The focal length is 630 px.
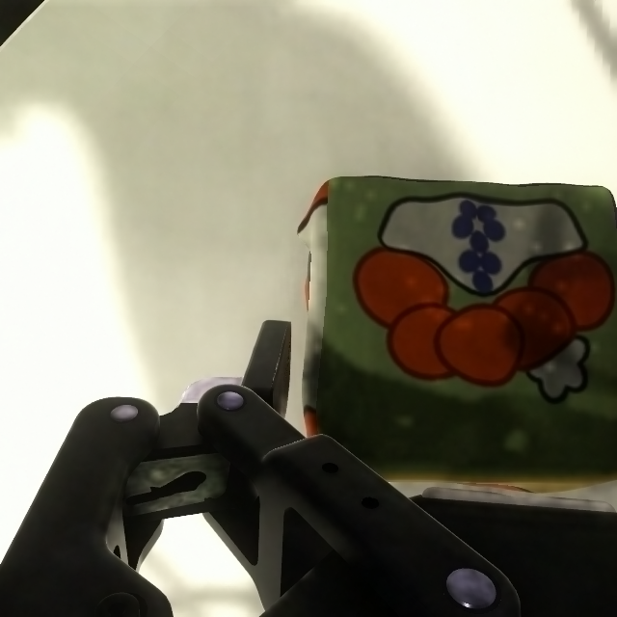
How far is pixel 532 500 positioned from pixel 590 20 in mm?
242

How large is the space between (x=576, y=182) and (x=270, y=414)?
189 millimetres

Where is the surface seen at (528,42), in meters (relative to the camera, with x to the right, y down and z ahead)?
(0.093, -0.112, 0.265)

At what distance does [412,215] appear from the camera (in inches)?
6.35

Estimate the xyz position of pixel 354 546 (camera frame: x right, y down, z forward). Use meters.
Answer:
(0.006, 0.031, 0.081)

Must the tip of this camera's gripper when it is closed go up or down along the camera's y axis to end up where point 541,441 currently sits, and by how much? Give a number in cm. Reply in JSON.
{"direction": "down", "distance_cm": 2.1}

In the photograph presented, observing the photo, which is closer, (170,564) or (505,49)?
(170,564)

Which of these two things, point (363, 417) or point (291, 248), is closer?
point (363, 417)

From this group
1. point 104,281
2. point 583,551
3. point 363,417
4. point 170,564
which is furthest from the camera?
point 104,281

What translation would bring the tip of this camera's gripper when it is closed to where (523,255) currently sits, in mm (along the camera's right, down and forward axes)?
(15, -22, -15)

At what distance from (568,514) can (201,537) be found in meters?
0.151

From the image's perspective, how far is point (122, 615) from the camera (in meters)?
0.071

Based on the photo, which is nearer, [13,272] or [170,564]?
[170,564]

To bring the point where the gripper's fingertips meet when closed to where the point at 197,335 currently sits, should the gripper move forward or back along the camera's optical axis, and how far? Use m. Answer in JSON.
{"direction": "forward", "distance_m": 0.065}

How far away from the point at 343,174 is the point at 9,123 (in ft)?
0.464

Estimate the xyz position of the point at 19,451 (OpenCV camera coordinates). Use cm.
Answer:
(-10.4, 5.2, 22.7)

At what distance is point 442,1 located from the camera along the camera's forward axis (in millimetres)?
272

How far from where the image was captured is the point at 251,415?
0.112m

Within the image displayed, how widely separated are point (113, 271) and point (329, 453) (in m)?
0.172

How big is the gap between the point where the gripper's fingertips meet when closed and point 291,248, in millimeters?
92

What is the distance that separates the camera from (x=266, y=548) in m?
0.102

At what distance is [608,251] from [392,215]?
0.055 metres

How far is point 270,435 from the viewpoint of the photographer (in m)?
0.107

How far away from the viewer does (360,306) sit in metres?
0.153

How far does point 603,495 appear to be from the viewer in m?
0.217

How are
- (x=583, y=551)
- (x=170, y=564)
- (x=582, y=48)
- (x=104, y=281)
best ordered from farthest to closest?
(x=582, y=48)
(x=104, y=281)
(x=170, y=564)
(x=583, y=551)

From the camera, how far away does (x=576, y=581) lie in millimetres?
84
